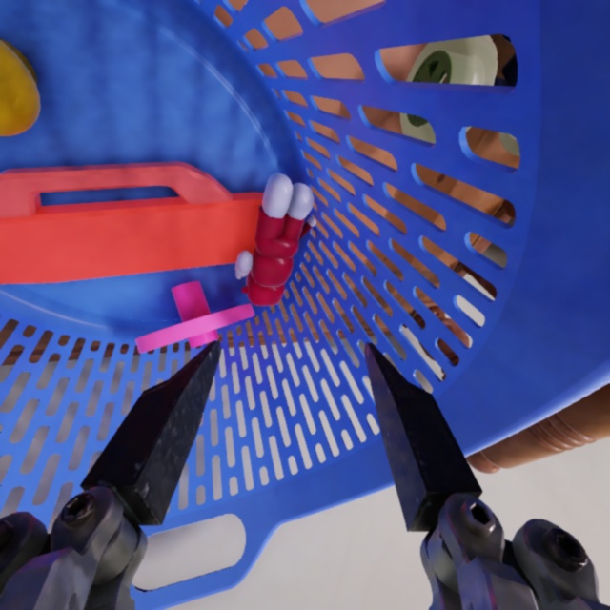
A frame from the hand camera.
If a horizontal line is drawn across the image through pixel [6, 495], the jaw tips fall above it.
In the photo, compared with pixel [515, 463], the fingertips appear higher.
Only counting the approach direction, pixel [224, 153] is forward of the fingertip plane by 189 mm.
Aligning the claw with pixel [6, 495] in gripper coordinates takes 273 mm to the left and 204 mm down.
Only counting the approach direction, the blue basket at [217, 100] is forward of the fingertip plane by 177 mm.
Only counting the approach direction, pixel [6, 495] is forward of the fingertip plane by 28 mm.
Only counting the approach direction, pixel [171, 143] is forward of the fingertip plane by 176 mm.
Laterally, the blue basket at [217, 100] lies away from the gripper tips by 66 mm to the left.
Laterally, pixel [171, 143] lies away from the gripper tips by 111 mm to the left.
